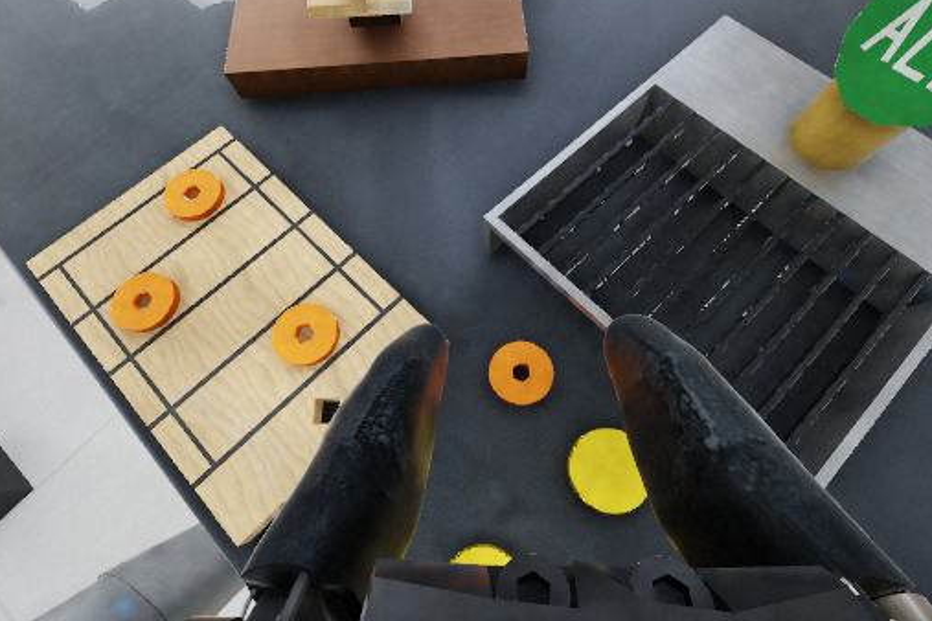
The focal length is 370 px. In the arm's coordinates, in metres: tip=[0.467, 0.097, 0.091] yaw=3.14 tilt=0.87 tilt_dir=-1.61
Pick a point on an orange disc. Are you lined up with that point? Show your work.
Orange disc: at (513, 350)
Where the gripper would land if lowered straight down: (511, 372)
Offset right in the picture ≈ 0.001 m
Offset up in the picture ≈ 0.008 m
Picture right, in the arm's axes = (cos(yaw), sin(yaw)) = (cos(3.14), sin(3.14)) = (-1.000, 0.002)
Picture up, in the arm's axes = (-sin(yaw), cos(yaw)) = (-0.002, -1.000)
Move = offset right * picture right + offset up * picture up = 0.001 * (-1.000, 0.002) + 0.008 * (-0.002, -1.000) = (-0.001, -0.008) m
Goal = tip + move = (0.467, 0.097) + (-0.001, -0.008) = (0.466, 0.089) m
Distance to move = sqrt((-0.001)^2 + (-0.008)^2) = 0.008 m
Lined up (within 0.02 m)? 0.008 < 0.02, so yes
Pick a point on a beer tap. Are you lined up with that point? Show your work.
Beer tap: at (697, 111)
Where the gripper would land if lowered straight down: (511, 372)
Offset right in the picture ≈ 0.080 m
Offset up in the picture ≈ 0.106 m
Picture right, in the arm's axes = (cos(yaw), sin(yaw)) = (cos(3.14), sin(3.14)) = (-1.000, 0.002)
Picture up, in the arm's axes = (-sin(yaw), cos(yaw)) = (-0.002, -1.000)
Move = offset right * picture right + offset up * picture up = 0.080 * (-1.000, 0.002) + 0.106 * (-0.002, -1.000) = (-0.080, -0.106) m
Goal = tip + move = (0.467, 0.097) + (-0.080, -0.106) = (0.387, -0.009) m
Distance to move = sqrt((-0.080)^2 + (-0.106)^2) = 0.133 m
Lined up (within 0.02 m)? 0.133 >= 0.02, so no
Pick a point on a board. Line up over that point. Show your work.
Board: at (175, 383)
Where the gripper would land if lowered straight down: (511, 372)
Offset right in the picture ≈ -0.134 m
Offset up in the picture ≈ -0.005 m
Picture right, in the arm's axes = (cos(yaw), sin(yaw)) = (cos(3.14), sin(3.14)) = (-1.000, 0.002)
Picture up, in the arm's axes = (-sin(yaw), cos(yaw)) = (-0.002, -1.000)
Move = offset right * picture right + offset up * picture up = -0.134 * (-1.000, 0.002) + (-0.005) * (-0.002, -1.000) = (0.134, 0.005) m
Goal = tip + move = (0.467, 0.097) + (0.134, 0.005) = (0.601, 0.102) m
Distance to move = sqrt(0.134^2 + 0.005^2) = 0.134 m
Lined up before the move (within 0.02 m)? 0.134 >= 0.02, so no
